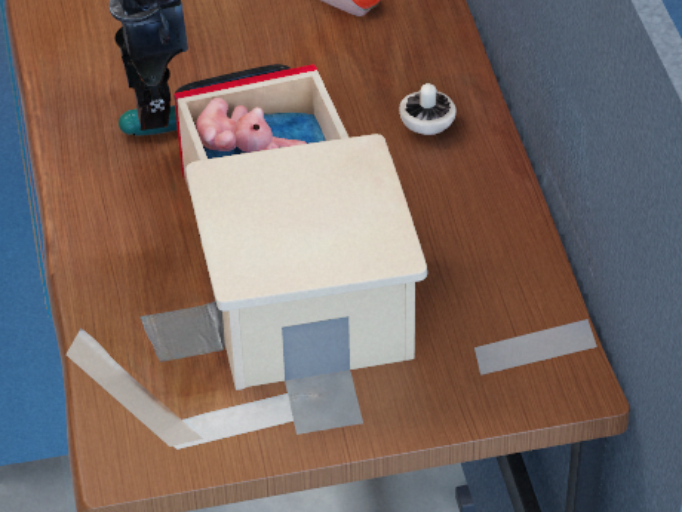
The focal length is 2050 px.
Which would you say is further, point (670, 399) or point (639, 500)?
point (639, 500)

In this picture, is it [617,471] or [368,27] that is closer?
[617,471]

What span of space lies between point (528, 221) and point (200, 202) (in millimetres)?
280

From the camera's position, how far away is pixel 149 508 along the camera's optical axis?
1.442 meters

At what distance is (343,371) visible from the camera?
1514 millimetres

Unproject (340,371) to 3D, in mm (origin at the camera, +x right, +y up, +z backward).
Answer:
(-1, -85, -1514)

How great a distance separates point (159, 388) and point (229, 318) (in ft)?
0.305

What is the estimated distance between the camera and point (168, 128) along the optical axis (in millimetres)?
1694

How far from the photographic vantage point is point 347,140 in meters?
1.542

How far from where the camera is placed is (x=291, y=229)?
1475 mm

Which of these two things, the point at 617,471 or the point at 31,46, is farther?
the point at 31,46

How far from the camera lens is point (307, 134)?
162.5 cm

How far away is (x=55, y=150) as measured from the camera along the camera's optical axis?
169.2cm

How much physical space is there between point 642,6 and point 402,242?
0.253 meters

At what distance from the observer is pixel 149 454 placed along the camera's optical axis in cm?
146.3

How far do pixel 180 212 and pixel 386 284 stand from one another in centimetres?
25.5

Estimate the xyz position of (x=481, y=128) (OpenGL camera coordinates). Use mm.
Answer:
(116, 106, -1702)
